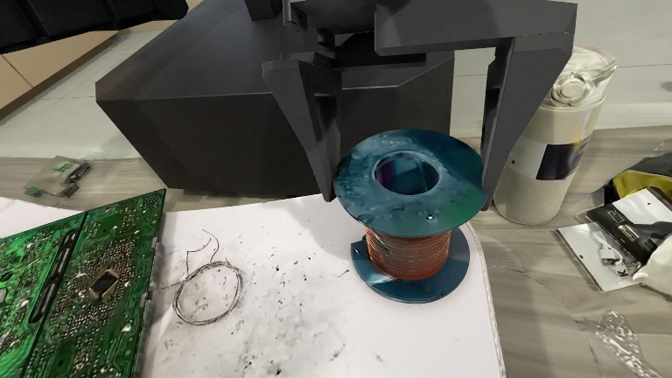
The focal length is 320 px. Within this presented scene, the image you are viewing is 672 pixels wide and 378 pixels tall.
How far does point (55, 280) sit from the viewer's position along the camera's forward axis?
0.825ft

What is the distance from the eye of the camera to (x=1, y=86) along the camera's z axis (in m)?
1.16

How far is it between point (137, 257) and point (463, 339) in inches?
9.25

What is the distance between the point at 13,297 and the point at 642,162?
2.629ft

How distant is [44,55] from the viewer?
127.6cm

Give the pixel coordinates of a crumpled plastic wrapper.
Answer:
[614,326]

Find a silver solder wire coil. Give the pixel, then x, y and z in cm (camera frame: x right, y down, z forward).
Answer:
(186, 281), at (-11.0, 6.8, 23.9)

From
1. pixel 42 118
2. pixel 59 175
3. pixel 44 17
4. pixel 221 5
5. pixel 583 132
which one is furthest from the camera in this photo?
pixel 42 118

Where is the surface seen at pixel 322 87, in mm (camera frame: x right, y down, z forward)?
(-7, -53, 171)

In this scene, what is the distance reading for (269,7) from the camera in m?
0.61

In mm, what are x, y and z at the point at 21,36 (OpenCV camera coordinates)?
(-379, -184, 391)

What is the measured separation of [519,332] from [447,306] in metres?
0.28

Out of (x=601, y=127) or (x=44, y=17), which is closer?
(x=44, y=17)

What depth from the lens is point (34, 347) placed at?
8.41 inches

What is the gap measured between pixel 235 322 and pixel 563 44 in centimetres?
22.2

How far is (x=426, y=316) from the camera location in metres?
0.19

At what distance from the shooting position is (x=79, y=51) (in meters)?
1.40

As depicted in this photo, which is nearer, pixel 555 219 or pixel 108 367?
pixel 108 367

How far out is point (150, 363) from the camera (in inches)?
8.00
